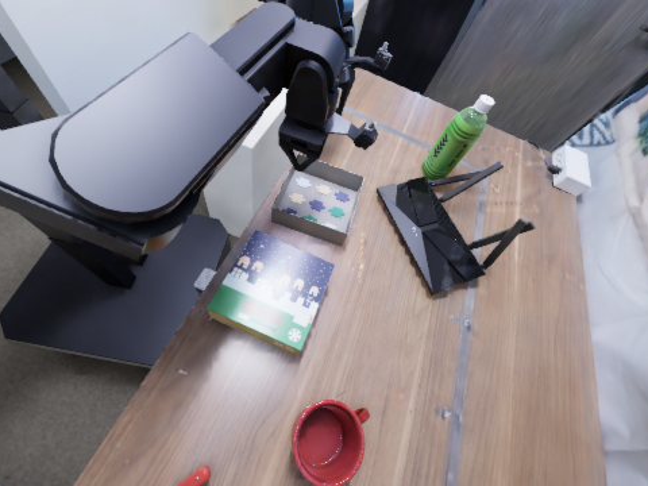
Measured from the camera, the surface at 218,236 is 122.3 cm away.
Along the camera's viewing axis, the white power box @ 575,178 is 78.3 cm out.
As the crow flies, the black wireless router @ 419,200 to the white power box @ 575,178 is 48.2 cm.
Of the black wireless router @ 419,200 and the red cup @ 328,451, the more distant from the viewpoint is the black wireless router.
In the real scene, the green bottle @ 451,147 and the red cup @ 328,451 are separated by 61.9 cm, point to point.
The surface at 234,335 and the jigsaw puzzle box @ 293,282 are 12.9 cm apart.
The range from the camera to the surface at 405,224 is 62.1 cm.
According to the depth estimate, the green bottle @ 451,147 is 64.2 cm from the camera.
